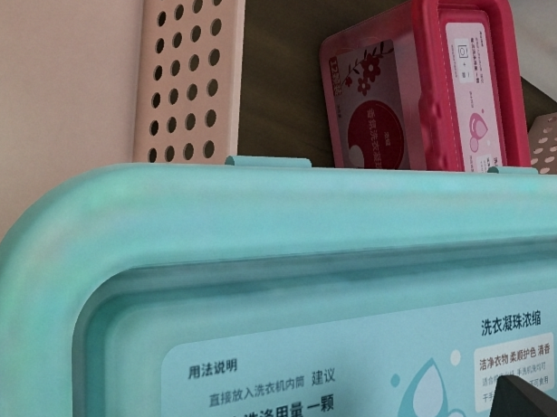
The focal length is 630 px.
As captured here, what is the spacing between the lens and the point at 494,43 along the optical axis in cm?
40.9

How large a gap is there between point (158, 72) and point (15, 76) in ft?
0.267

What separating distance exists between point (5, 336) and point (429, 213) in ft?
0.289

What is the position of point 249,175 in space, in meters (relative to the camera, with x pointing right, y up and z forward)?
(-0.005, 0.006, 0.108)

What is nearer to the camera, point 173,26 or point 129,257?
point 129,257

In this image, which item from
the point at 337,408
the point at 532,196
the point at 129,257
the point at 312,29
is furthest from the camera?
the point at 312,29

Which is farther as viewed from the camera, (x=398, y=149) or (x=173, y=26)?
(x=398, y=149)

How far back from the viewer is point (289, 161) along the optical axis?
0.396 ft

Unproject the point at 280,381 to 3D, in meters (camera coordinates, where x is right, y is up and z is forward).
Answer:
(0.000, -0.032, 0.118)

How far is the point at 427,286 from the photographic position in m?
0.143

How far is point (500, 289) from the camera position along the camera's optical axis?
160 millimetres

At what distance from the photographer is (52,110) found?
12.18 inches

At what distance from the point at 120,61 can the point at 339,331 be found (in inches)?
9.91

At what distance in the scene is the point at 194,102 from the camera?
30.1 cm

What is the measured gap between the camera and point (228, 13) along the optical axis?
287 mm

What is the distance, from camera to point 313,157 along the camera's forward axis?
1.414 ft

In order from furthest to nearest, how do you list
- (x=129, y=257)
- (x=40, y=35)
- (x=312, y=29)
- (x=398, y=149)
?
(x=312, y=29) > (x=398, y=149) > (x=40, y=35) > (x=129, y=257)

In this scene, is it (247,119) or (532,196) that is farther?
(247,119)

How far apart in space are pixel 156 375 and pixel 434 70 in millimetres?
292

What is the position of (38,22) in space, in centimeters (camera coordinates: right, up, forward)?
(-11.9, 9.2, 30.6)

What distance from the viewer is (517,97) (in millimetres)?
412

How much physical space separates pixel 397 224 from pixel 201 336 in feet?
0.156

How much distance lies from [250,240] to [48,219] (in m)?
0.034
